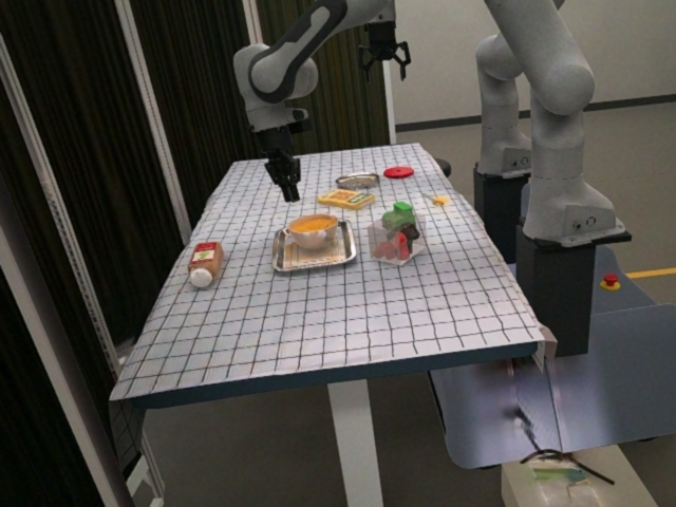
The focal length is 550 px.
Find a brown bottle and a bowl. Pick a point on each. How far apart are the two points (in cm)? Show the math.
Brown bottle: pixel (204, 256), depth ≈ 121.5 cm
Bowl: pixel (306, 239), depth ≈ 125.2 cm
Offset in the image plane ≈ 22.2 cm
Depth offset = 125.2 - 121.5 = 3.7 cm
Distance = √(offset in the image plane² + depth offset²) = √(22.2² + 3.7²) = 22.5 cm
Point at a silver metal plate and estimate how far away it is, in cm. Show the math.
Location: (352, 181)
Opposite edges: (335, 180), (377, 180)
Apparent size = 377 - 335 = 42 px
True size ≈ 13.5 cm
Distance from the camera = focal length × true size / apparent size = 550 × 13.5 / 42 = 176.8 cm
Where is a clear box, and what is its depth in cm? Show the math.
Location: (398, 228)
Opposite edges: (368, 238), (426, 238)
Apparent size = 426 - 368 = 58 px
True size ≈ 13.5 cm
Distance from the camera = focal length × true size / apparent size = 550 × 13.5 / 58 = 128.0 cm
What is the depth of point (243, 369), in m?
0.892
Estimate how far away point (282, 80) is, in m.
1.096
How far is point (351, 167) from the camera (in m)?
1.903
